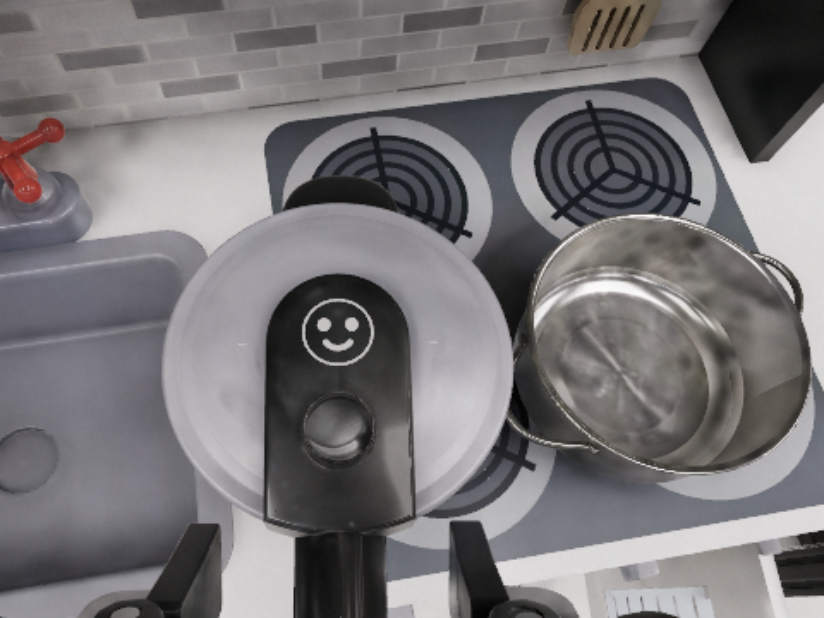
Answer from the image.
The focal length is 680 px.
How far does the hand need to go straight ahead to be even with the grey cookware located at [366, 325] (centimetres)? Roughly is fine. 8
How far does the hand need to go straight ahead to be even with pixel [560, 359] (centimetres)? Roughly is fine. 19
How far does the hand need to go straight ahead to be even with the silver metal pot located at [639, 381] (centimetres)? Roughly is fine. 18
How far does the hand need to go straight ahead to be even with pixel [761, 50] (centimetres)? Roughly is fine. 23
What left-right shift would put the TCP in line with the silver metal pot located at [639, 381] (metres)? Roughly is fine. right by 0.15
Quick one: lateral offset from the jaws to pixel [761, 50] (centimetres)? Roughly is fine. right by 23
